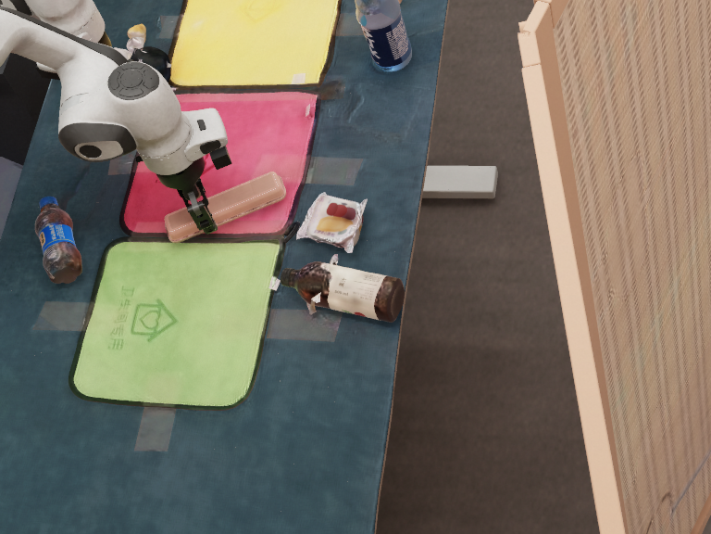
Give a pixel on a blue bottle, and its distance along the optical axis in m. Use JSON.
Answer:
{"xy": [391, 24], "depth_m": 2.355}

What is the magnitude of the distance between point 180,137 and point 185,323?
0.993 ft

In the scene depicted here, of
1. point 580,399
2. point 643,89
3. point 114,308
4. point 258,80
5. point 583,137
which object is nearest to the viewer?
point 580,399

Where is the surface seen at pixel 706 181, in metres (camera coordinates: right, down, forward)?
(0.464, -0.113, 1.955)

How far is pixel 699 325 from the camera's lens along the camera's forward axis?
2.18 metres

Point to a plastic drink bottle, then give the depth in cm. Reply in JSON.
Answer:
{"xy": [56, 268], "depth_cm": 232.9}

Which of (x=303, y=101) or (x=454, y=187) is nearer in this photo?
(x=303, y=101)

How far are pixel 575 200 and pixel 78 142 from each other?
0.91 metres

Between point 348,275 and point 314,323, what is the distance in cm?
9.8

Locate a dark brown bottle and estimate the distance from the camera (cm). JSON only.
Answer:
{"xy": [386, 293], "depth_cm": 215.6}

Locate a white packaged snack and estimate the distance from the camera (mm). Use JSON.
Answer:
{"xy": [324, 217], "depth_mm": 2301}

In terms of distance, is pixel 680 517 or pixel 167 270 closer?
pixel 167 270

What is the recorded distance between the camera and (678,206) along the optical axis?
1.86m

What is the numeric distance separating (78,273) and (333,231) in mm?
421

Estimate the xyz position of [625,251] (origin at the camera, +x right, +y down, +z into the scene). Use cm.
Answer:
(31.2, -1.8, 171.2)

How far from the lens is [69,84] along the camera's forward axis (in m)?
2.14

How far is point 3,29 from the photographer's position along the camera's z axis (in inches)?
79.36

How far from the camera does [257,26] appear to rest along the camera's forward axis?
257.3 cm

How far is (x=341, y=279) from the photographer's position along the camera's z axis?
218.7cm

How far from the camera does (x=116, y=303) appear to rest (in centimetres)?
233.1

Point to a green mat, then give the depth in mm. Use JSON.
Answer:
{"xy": [211, 292], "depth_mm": 2300}

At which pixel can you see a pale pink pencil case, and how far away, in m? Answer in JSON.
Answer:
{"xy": [231, 200], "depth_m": 2.349}

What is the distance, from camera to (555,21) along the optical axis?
1246 millimetres
